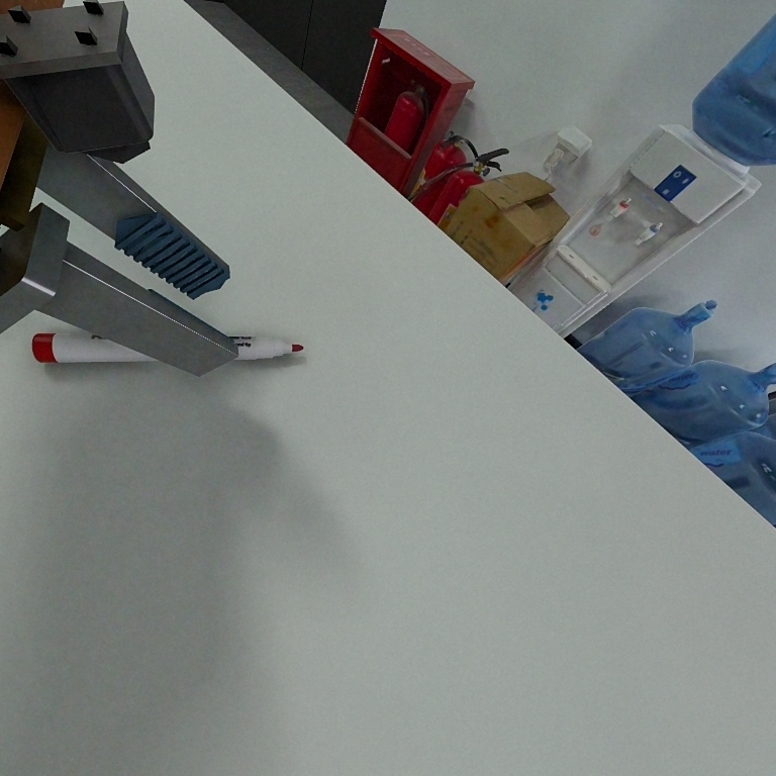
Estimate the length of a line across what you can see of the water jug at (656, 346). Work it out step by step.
Actual span ~ 26.5 cm
Endpoints: (637, 308), (671, 376)
Span in pixels = sqrt((671 - 637)**2 + (376 - 308)**2) = 76 px
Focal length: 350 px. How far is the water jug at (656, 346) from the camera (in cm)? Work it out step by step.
Depth = focal length * actual span / span in pixels = 350 * 26.5 / 76 = 122.0 cm
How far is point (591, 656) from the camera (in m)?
0.17
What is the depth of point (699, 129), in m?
0.88
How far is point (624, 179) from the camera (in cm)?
100.4
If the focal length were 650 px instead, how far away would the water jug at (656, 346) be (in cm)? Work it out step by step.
Depth = focal length * actual span / span in pixels = 650 * 26.5 / 76 = 226.6 cm
